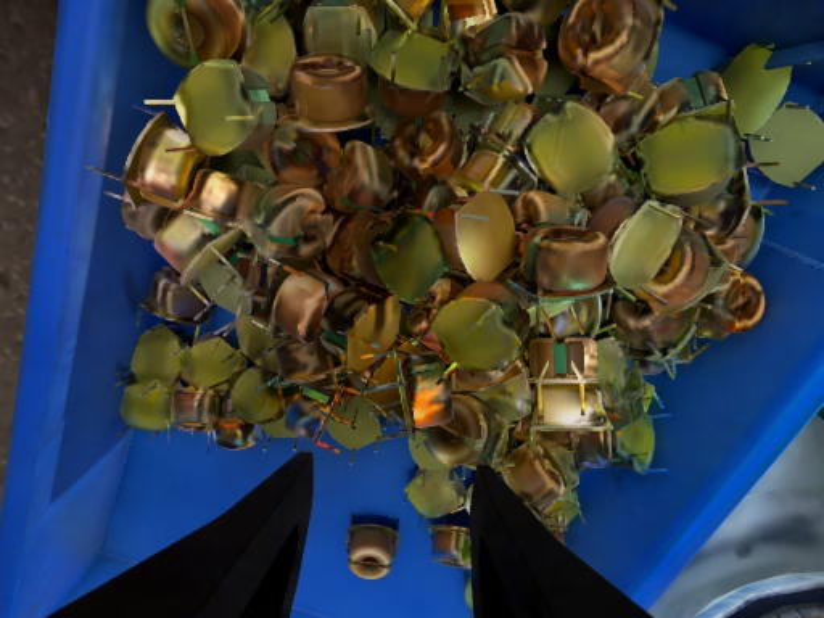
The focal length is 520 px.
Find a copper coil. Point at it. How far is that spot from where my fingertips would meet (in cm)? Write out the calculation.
Where the fingertips would meet: at (393, 480), depth ≈ 11.5 cm
Copper coil: at (411, 271), depth ≈ 17.6 cm
Ahead = object depth - fingertip depth = 17.6 - 11.5 = 6.1 cm
Right of the fingertips ≈ 0.4 cm
Down from the fingertips ≈ -5.1 cm
Distance = √(ahead² + right² + down²) = √(6.1² + 0.4² + (-5.1)²) = 8.0 cm
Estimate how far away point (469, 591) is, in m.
0.319
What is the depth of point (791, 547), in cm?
31.4
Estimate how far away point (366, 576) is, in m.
0.300
